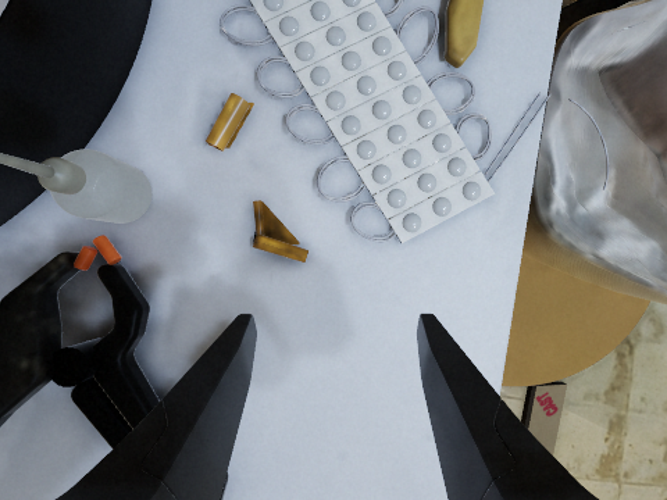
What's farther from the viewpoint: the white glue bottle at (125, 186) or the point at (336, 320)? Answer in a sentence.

Ranking the white glue bottle at (125, 186) and the point at (336, 320) by depth, the farther comes out as the point at (336, 320).

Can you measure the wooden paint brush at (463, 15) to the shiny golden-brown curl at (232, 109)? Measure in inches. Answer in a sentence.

The actual distance between the wooden paint brush at (463, 15) and the shiny golden-brown curl at (232, 109) is close to 6.9 inches.

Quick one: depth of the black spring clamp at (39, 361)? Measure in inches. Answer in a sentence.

Relative to the camera, the black spring clamp at (39, 361) sits at a depth of 8.6 inches.

